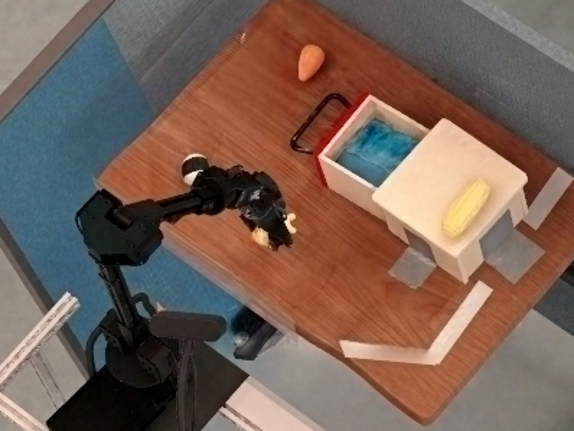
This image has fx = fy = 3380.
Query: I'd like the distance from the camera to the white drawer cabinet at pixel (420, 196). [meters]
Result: 4.46 m.
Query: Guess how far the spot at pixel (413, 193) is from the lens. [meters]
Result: 4.47 m.
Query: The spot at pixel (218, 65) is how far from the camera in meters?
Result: 4.73 m.
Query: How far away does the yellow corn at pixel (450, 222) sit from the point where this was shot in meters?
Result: 4.40 m.
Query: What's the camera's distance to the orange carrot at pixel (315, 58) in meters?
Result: 4.68 m.
